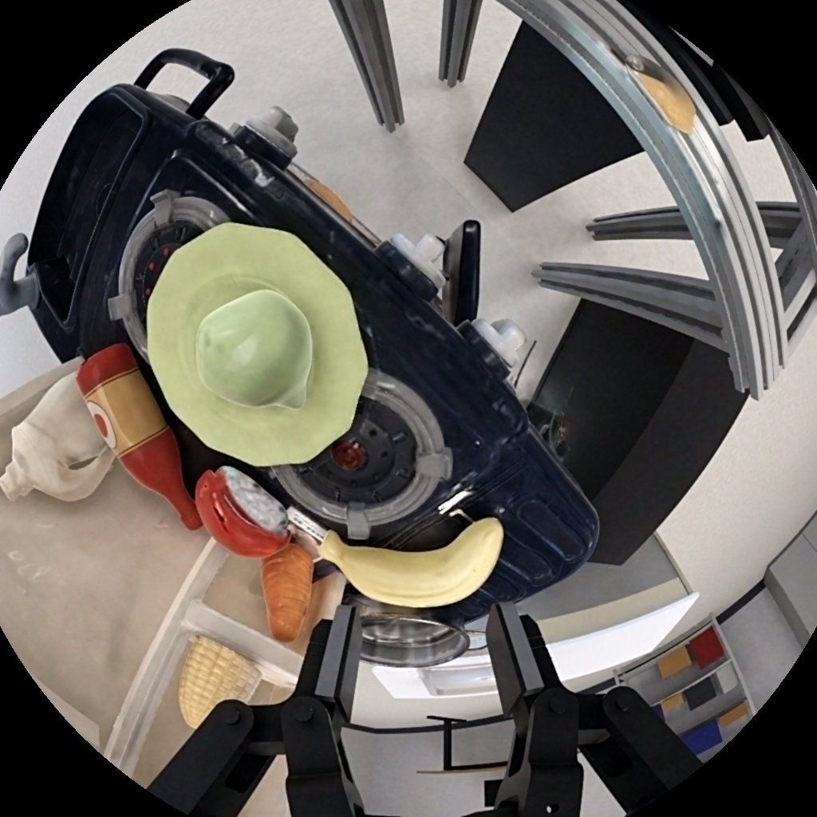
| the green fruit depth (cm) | 7.5 |
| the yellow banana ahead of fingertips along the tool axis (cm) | 4.5 |
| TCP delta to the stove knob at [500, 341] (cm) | 2.9 to the right / 9.2 up / 5.0 forward |
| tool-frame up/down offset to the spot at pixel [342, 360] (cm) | 8.6 up |
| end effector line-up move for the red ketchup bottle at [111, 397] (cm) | 14.2 to the left / 7.6 up |
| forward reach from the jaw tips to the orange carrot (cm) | 5.6 |
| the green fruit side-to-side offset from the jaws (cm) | 4.6 to the left |
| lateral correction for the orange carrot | left |
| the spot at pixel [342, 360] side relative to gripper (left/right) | left |
